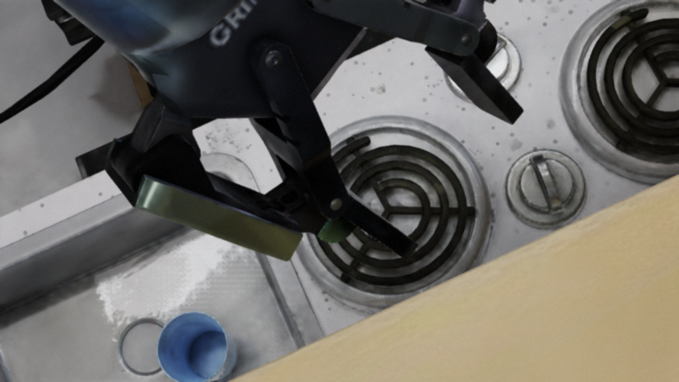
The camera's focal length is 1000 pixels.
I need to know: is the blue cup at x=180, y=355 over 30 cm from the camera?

Yes

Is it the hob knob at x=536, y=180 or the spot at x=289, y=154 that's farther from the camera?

The hob knob at x=536, y=180

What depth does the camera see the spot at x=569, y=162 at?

66.1 cm

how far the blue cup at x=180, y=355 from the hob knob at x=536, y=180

27.7 cm

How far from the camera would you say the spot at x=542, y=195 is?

65.1 cm

